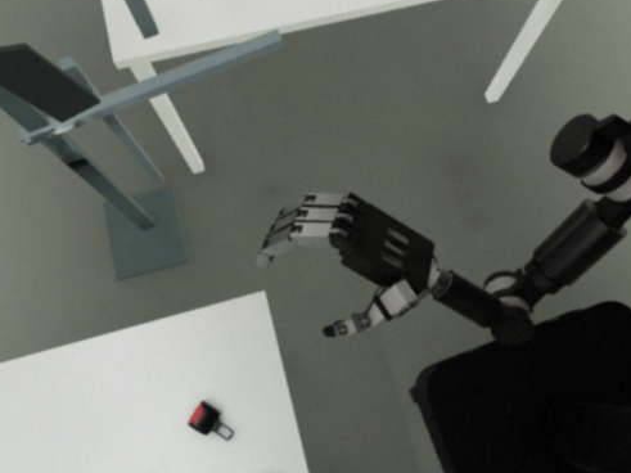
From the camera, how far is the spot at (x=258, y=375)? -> 111.8 cm
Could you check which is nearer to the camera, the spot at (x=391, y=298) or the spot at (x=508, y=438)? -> the spot at (x=391, y=298)
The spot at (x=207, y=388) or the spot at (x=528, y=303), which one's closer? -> the spot at (x=528, y=303)
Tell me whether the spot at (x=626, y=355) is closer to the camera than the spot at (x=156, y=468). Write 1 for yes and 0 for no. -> 0
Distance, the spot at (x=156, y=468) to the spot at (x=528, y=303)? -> 75.8 cm
